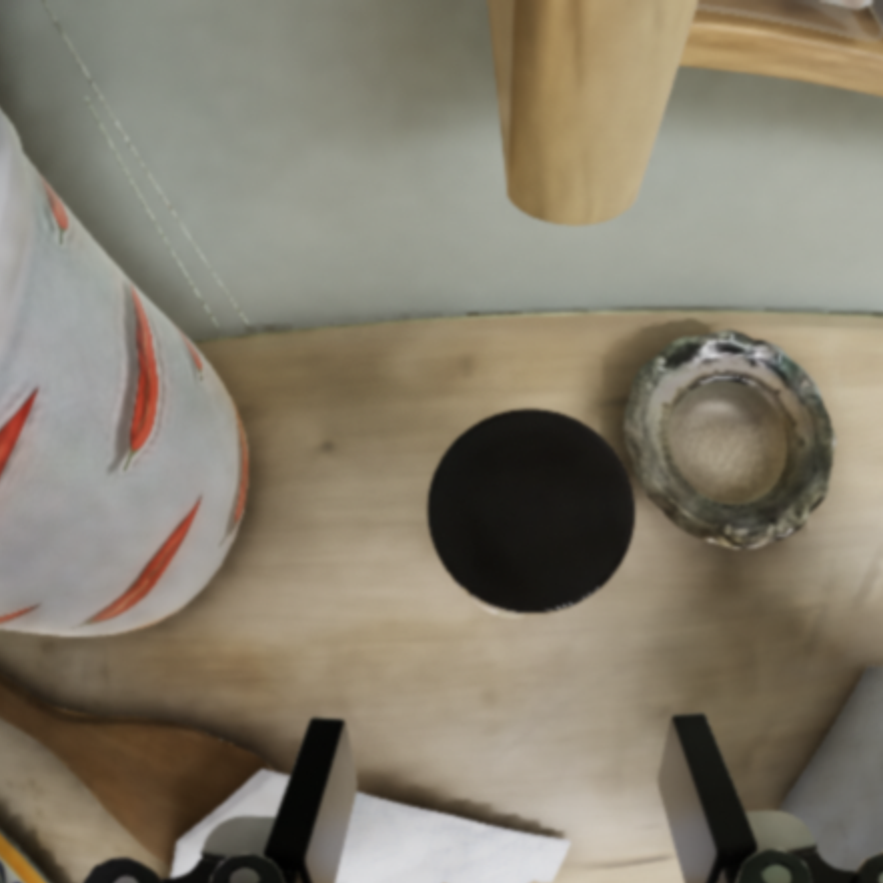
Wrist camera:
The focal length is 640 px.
Question: Tell me the distance from the viewpoint to the small dish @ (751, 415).
Answer: 26.4 cm.

Question: Figure out whether the small dish lies left or right of the hand.
Answer: Right.

Question: Could you work out how far sideways the hand must move to line up with the wooden utensil @ (137, 781)?
Answer: Left by 15.3 cm.

Question: from the fingertips, is the surface at (793, 731) under 9 cm away
Answer: No.

